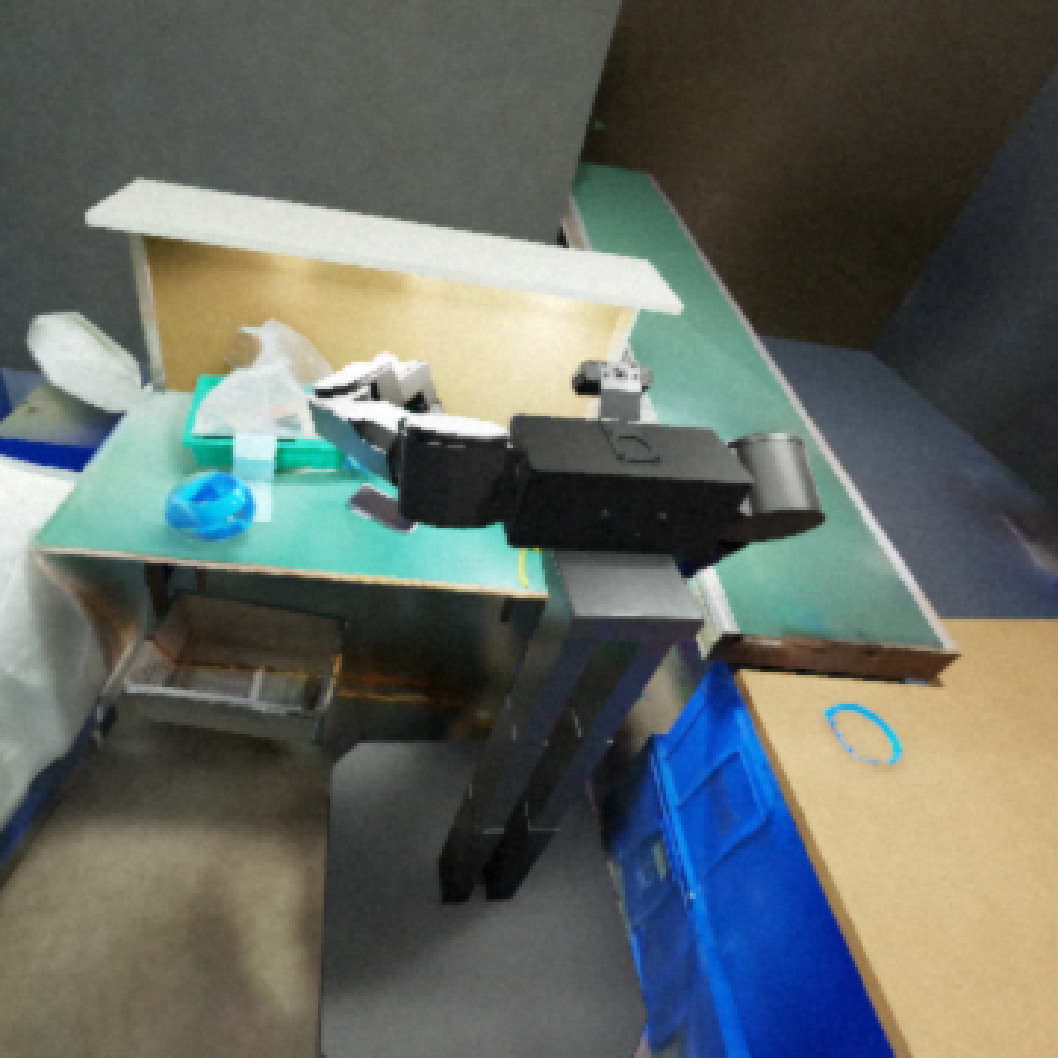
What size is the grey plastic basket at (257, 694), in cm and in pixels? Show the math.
Physical span ≈ 48.1 cm
Edges: (141, 649), (329, 682)
Span in the image = √((329 - 141)² + (682 - 649)²) = 191 px
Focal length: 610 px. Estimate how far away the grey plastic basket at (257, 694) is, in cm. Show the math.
Distance = focal length · physical span / span in the image = 610 · 48.1 / 191 = 153.6 cm
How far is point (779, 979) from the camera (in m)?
0.967
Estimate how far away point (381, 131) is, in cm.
221.3
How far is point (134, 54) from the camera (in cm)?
206.0
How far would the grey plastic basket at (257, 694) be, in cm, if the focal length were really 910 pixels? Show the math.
Distance = focal length · physical span / span in the image = 910 · 48.1 / 191 = 229.2 cm
